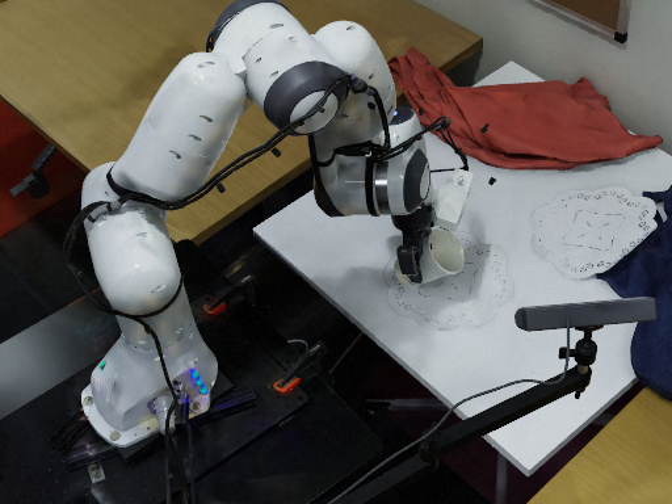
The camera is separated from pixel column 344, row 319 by 2.9 metres.
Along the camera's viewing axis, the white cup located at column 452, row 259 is 1.9 metres out.
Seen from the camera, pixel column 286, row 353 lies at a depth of 1.8 metres.
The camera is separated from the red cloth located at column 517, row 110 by 2.2 metres.
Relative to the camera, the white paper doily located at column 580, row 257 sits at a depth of 2.0 metres.
